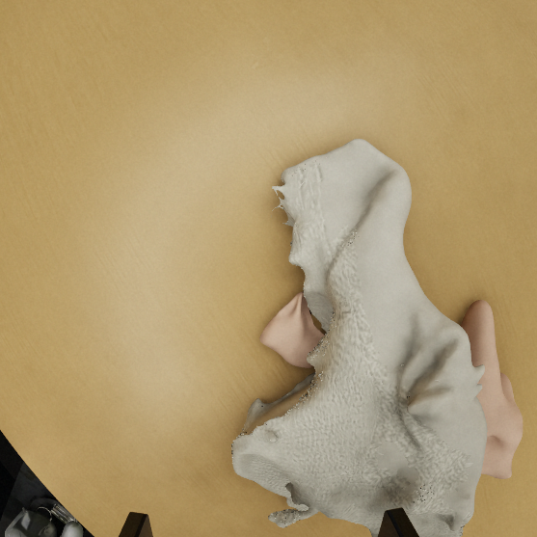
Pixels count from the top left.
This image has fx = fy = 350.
Q1. Please estimate how far the light grey cloth @ [384, 383] lies ahead of the gripper tips along its pointing axis. Give it in centimeters.
A1. The fingertips would draw level with the light grey cloth @ [384, 383] after a forward move of 8.0 cm.

Q2. For pointing straight at the light grey cloth @ [384, 383], is the needed shift up or down in the camera frame?
A2. Per the wrist feed, pointing the jaws at the light grey cloth @ [384, 383] needs a move up.

Q3. Determine the vertical component, in the gripper camera image, of pixel [472, 78]'s offset from the gripper's pointing line. Give it in centimeters.
A3. Relative to where the jaws point in the wrist view, pixel [472, 78] is 27.1 cm up.

Q4. With 10 cm more along my pointing direction, would I still be short of pixel [83, 402]? Answer yes or no.
A4. Yes.

Q5. I'm aiming for the light grey cloth @ [384, 383]: left or right from here?
A5. To bring the tool in line with the light grey cloth @ [384, 383], nudge it right.

Q6. Does the TCP fall short of pixel [472, 78] after 9.7 cm along its heading? Answer yes or no.
A6. Yes.

